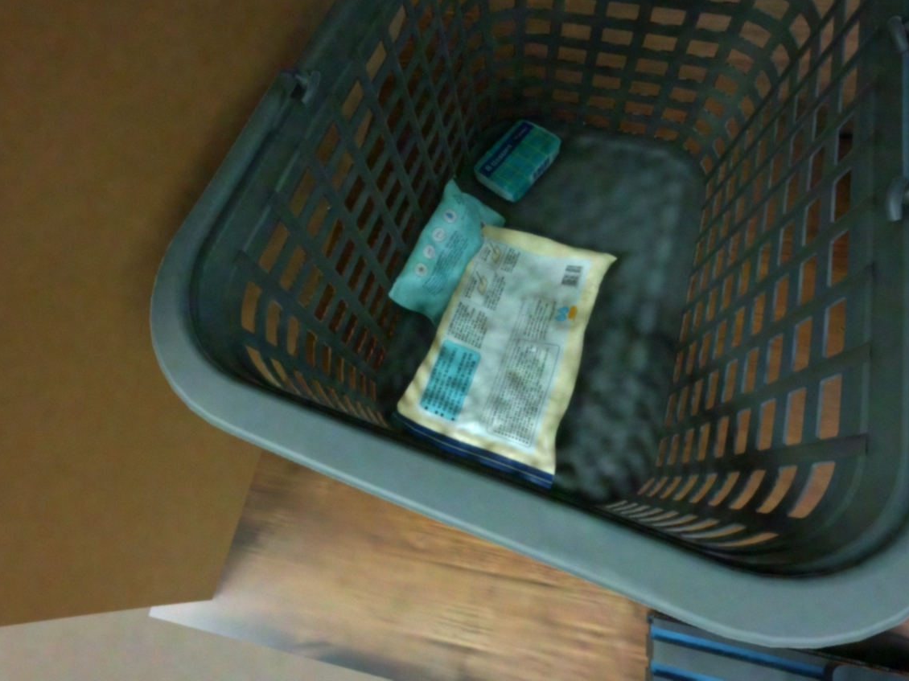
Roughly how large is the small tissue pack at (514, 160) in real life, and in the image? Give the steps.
Real span ≈ 8.1 cm
Opposite edges: (490, 189), (544, 128)
Apparent span = √((544 - 490)² + (189 - 128)²) = 81 px
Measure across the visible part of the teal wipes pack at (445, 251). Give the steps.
Real span ≈ 5.2 cm
Opposite edges: (419, 235), (467, 265)
Apparent span = √((467 - 419)² + (265 - 235)²) = 57 px
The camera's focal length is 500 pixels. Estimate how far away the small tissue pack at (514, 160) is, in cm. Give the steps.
Depth = focal length · real span / apparent span = 500 · 8.1 / 81 = 50.0 cm
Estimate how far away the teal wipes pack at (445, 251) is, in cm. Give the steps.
Depth = focal length · real span / apparent span = 500 · 5.2 / 57 = 45.6 cm
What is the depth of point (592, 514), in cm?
15.6
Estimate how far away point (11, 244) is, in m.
0.230
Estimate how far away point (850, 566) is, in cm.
14.4
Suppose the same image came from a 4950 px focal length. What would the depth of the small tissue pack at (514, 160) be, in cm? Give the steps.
Depth = focal length · real span / apparent span = 4950 · 8.1 / 81 = 495.0 cm
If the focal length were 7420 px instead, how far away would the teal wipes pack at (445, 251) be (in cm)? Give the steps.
Depth = focal length · real span / apparent span = 7420 · 5.2 / 57 = 676.9 cm
